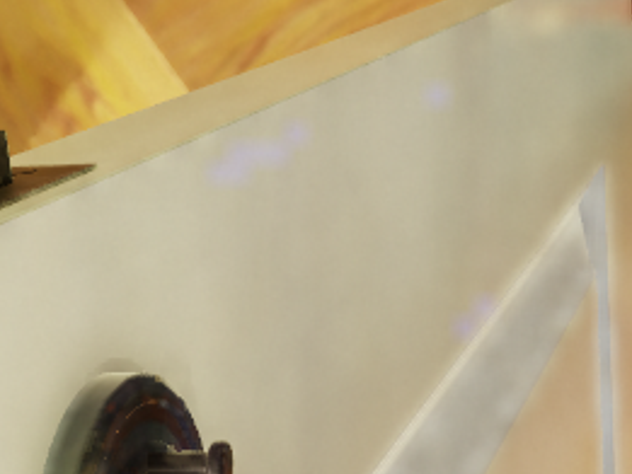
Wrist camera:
range to point (x=342, y=327) (centimetres)	45
point (x=199, y=27) distance to camera (centimetres)	124
point (x=395, y=259) z-depth (centimetres)	50
how much farther point (x=526, y=61) is than point (x=463, y=436) (centimetres)	10
depth at point (x=555, y=165) (centimetres)	79
point (x=410, y=293) camera depth (centimetres)	52
real distance point (x=395, y=259) to point (x=555, y=165) (centimetres)	31
